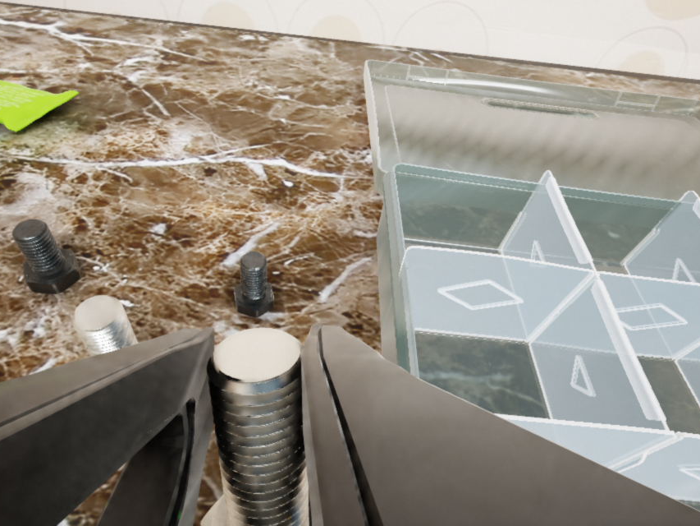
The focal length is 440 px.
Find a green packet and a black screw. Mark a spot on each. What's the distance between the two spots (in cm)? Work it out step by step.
Green packet: pixel (10, 103), depth ≈ 28.3 cm
Black screw: pixel (49, 271), depth ≈ 20.0 cm
Gap in the image plane ≈ 13.2 cm
Depth gap = 28.3 - 20.0 = 8.3 cm
Total distance = √(gap in the image plane² + depth gap²) = √(13.2² + 8.3²) = 15.6 cm
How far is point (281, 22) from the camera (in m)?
0.454
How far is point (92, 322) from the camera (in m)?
0.143
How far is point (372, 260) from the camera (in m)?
0.240
